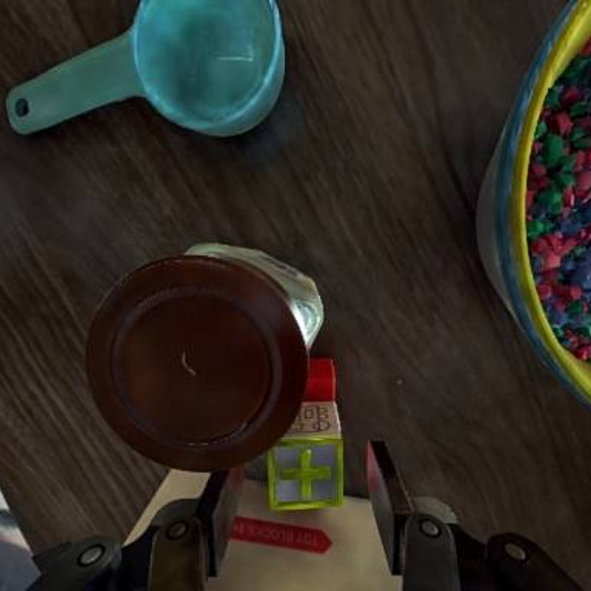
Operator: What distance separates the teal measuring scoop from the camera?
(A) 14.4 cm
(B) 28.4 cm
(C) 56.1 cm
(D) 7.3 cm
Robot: A
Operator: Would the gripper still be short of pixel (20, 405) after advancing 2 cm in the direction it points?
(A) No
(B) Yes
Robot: B
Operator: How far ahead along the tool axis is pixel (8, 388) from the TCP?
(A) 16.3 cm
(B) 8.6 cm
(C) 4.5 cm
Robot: C
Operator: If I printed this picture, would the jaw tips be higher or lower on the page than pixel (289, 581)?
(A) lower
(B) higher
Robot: B
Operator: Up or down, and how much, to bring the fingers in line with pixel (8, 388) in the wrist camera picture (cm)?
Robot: 1.0 cm up.
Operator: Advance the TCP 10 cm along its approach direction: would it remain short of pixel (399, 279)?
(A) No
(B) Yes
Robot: A
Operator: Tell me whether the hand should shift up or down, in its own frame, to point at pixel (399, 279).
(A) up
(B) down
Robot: A
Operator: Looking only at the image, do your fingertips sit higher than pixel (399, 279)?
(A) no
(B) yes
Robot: A
